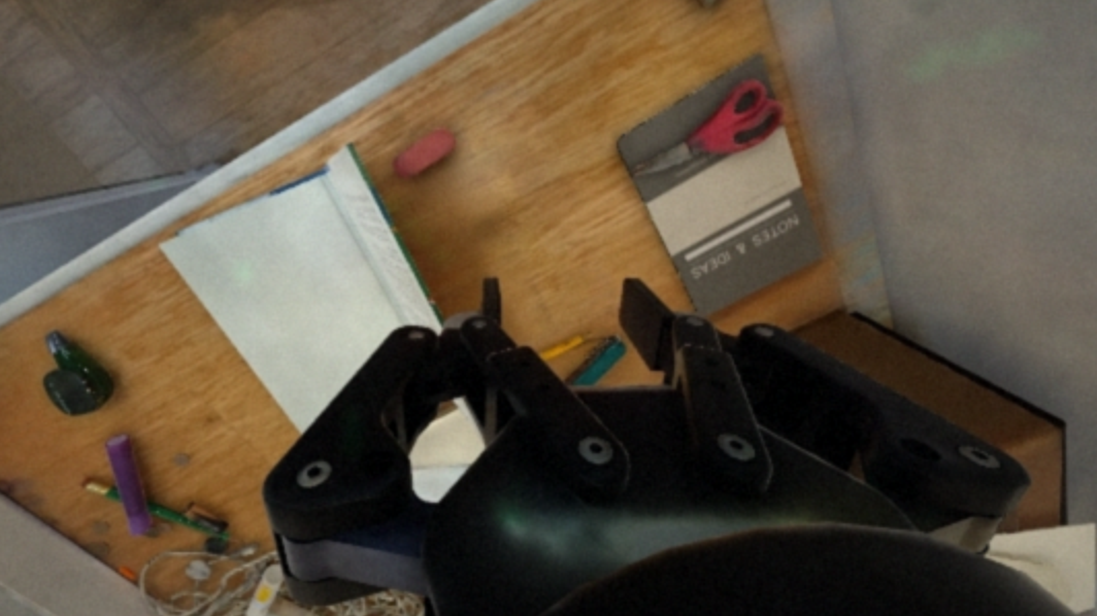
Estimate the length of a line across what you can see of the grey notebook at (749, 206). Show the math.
True span ≈ 13.0 cm
Edges: (666, 247), (799, 182)
Span in the image = √((799 - 666)² + (247 - 182)²) = 148 px
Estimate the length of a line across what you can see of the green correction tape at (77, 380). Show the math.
True span ≈ 5.3 cm
Edges: (48, 397), (90, 355)
Span in the image = √((90 - 48)² + (397 - 355)²) = 59 px
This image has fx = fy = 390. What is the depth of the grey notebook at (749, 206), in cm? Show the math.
Distance from the camera = focal length × true span / span in the image = 390 × 13.0 / 148 = 34.3 cm
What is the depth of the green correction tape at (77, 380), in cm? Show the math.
Distance from the camera = focal length × true span / span in the image = 390 × 5.3 / 59 = 35.0 cm
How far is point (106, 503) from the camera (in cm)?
43.9
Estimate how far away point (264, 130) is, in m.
0.996
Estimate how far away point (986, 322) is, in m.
0.320
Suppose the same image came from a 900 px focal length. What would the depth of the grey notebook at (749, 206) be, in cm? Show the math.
Distance from the camera = focal length × true span / span in the image = 900 × 13.0 / 148 = 79.1 cm
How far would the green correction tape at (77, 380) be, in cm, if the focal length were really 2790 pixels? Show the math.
Distance from the camera = focal length × true span / span in the image = 2790 × 5.3 / 59 = 250.6 cm
